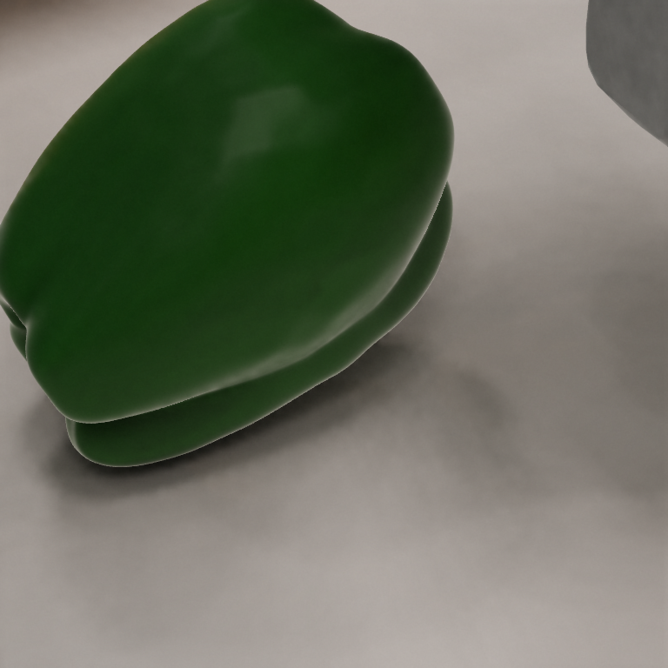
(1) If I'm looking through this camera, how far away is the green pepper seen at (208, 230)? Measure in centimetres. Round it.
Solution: 58 cm
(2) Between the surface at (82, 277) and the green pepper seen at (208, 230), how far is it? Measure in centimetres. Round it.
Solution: 3 cm
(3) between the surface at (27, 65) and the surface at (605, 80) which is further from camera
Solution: the surface at (27, 65)
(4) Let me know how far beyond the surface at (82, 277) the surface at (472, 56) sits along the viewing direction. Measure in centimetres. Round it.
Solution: 18 cm
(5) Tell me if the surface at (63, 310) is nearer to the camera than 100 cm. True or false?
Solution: true
